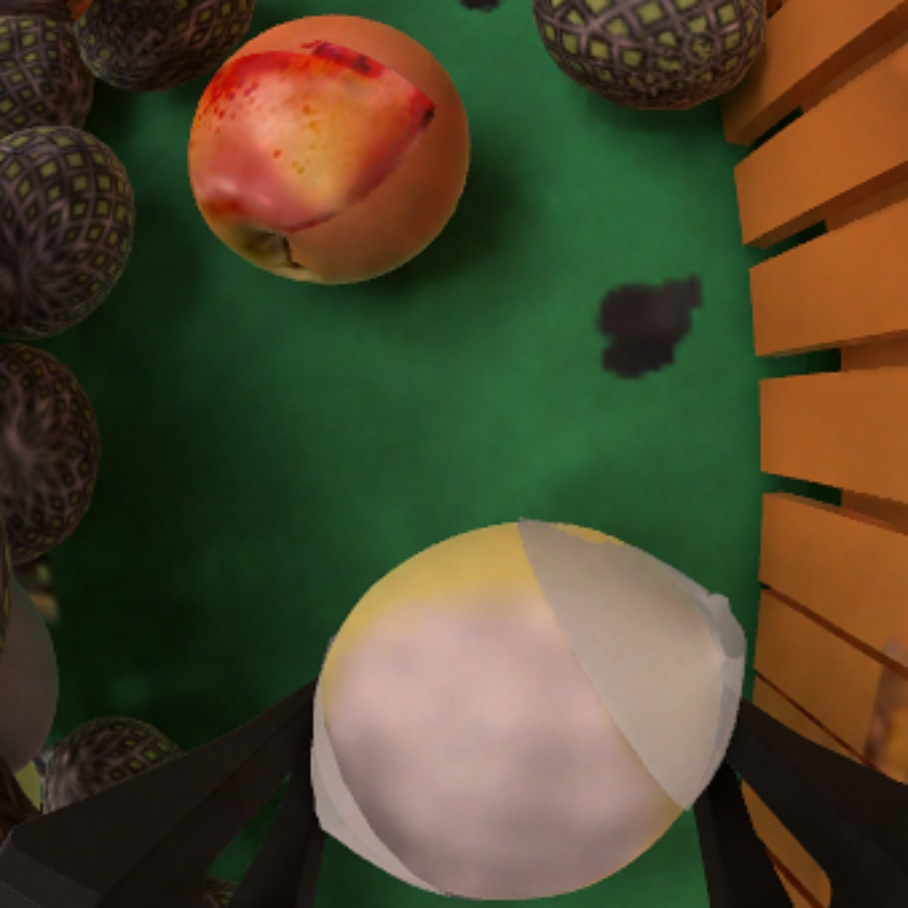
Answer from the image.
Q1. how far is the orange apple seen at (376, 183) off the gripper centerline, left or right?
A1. 0.030 m left

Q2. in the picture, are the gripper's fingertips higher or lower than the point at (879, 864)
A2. higher

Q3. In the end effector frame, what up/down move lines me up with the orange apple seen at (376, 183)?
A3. 0.104 m up

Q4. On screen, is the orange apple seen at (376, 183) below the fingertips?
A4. no

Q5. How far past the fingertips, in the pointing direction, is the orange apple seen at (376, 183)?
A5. 0.040 m

